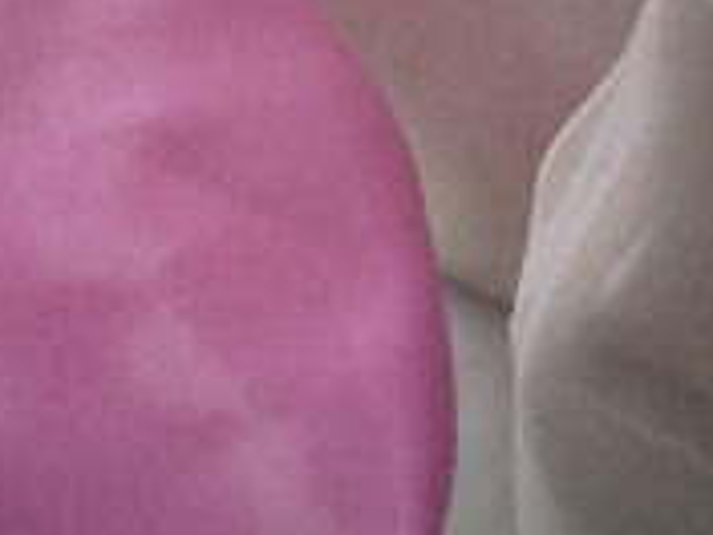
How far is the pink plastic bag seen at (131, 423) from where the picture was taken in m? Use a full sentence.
The pink plastic bag seen at (131, 423) has a depth from the camera of 0.277 meters.
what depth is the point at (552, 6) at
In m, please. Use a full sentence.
The point at (552, 6) appears at a camera distance of 0.321 meters.
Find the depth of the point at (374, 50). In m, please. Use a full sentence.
The camera sees the point at (374, 50) at a depth of 0.360 meters.
